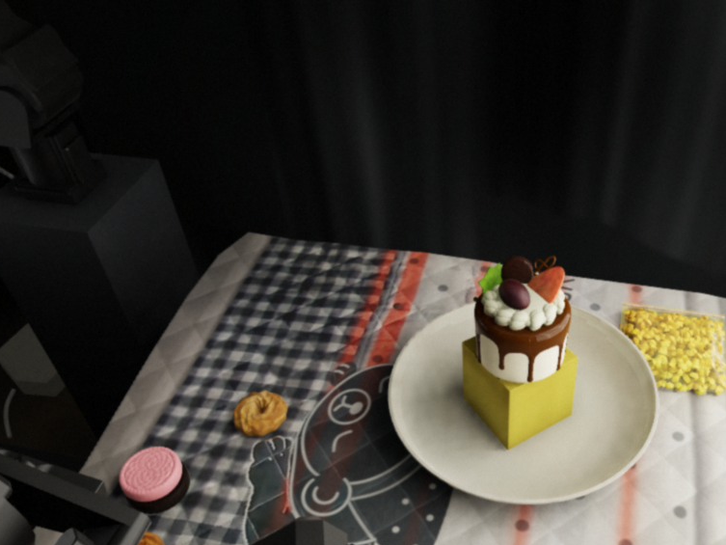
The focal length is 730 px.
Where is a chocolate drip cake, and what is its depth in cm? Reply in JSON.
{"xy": [517, 313], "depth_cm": 45.3}
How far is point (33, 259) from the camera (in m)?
0.772
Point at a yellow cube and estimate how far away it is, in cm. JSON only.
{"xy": [498, 412], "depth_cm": 50.3}
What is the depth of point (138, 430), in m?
0.540
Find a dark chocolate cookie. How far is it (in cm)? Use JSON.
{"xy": [174, 496], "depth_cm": 48.8}
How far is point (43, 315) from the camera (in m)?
0.835
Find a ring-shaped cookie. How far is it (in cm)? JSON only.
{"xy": [253, 410], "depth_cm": 54.3}
